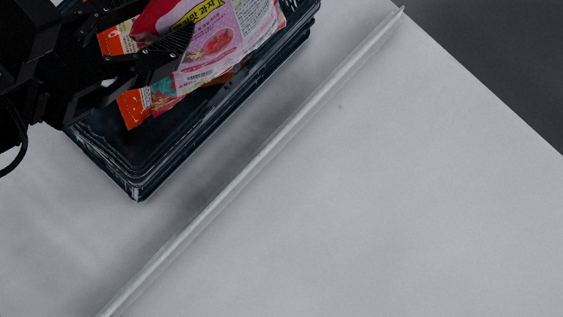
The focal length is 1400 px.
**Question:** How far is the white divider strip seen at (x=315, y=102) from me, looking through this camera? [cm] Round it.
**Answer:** 169 centimetres.

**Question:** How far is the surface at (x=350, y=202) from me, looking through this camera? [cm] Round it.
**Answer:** 168 centimetres.

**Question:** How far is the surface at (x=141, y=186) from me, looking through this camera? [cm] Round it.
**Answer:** 154 centimetres.

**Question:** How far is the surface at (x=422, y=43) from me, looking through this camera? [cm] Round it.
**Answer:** 173 centimetres.

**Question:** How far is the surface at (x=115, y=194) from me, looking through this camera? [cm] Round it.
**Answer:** 166 centimetres.

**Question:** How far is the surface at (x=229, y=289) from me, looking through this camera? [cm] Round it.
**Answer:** 165 centimetres.

